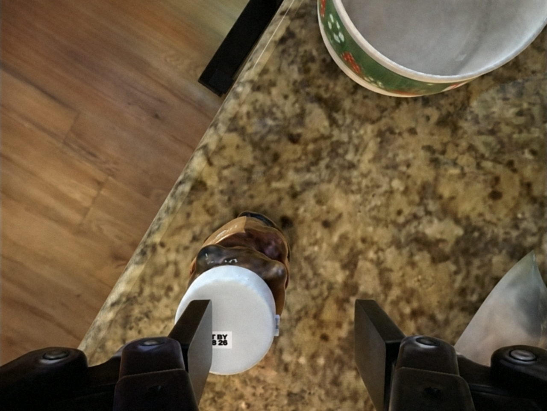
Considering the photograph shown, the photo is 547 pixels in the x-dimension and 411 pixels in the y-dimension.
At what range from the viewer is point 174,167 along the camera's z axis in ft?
3.850

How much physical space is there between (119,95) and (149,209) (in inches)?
13.26

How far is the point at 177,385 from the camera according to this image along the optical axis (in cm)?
6.4

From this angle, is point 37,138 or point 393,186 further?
point 37,138

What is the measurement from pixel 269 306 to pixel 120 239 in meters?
1.133

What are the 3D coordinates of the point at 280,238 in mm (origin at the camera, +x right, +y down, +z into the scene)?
(4, 19, 236)

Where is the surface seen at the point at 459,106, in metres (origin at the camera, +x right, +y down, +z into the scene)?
(0.134, -0.072, 0.291)

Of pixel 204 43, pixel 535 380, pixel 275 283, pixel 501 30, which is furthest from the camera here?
pixel 204 43

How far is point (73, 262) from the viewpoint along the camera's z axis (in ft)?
3.930

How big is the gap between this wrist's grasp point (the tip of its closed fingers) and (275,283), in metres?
0.044

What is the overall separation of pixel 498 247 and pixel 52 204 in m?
1.203

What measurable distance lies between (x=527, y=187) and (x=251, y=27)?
37.34 inches

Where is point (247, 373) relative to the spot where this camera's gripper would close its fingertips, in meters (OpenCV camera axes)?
(-0.023, 0.088, 0.170)

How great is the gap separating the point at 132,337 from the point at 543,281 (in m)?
0.313

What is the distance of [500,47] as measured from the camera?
23.4 centimetres

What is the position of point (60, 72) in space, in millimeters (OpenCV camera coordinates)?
(-609, -380, 1147)

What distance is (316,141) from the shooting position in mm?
292

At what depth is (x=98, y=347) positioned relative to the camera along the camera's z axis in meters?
0.306

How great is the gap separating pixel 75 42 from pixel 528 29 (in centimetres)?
121.9

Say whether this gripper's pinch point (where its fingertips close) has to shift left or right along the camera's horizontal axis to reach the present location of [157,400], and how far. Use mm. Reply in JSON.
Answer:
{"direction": "left", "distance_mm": 20}

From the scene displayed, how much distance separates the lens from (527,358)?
0.082 meters

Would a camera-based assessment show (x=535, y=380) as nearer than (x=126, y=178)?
Yes

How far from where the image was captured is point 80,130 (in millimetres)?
1163

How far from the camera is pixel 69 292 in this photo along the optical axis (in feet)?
3.957

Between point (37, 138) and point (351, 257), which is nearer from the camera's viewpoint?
point (351, 257)

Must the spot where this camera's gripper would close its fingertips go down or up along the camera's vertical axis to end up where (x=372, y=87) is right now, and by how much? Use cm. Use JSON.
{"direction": "up", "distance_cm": 11.4}

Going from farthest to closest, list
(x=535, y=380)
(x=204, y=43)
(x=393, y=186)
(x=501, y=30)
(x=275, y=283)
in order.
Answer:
(x=204, y=43) → (x=393, y=186) → (x=501, y=30) → (x=275, y=283) → (x=535, y=380)
